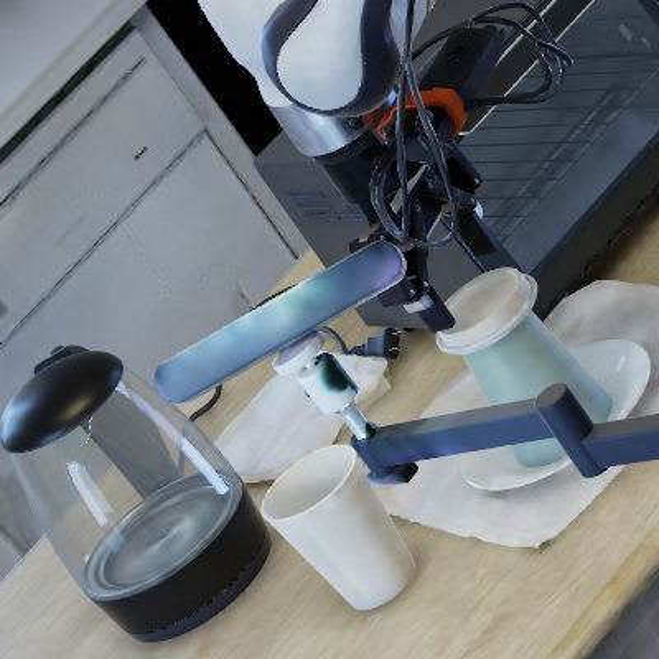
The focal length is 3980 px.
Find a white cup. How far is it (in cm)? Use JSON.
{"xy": [317, 496], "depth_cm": 306.4}
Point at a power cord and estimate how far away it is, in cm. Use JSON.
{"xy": [391, 350], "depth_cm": 336.4}
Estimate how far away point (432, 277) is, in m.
3.261
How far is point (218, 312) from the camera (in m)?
4.644
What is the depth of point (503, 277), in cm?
304.7
